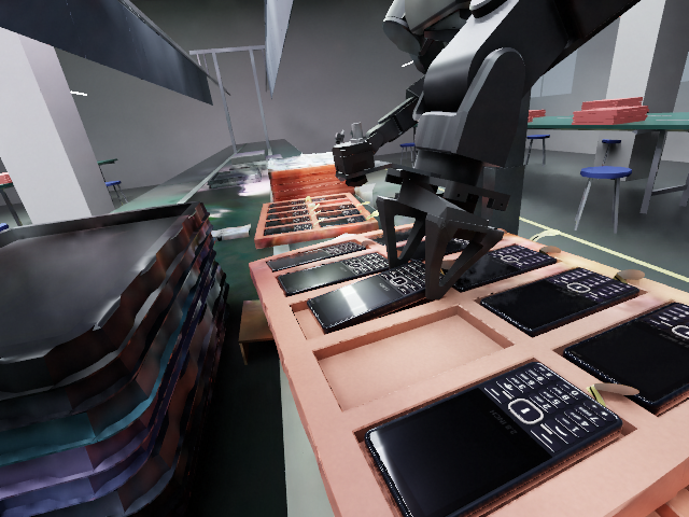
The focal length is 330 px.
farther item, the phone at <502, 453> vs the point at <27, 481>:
the point at <27, 481>
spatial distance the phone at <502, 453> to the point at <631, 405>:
8 centimetres
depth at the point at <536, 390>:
20 centimetres
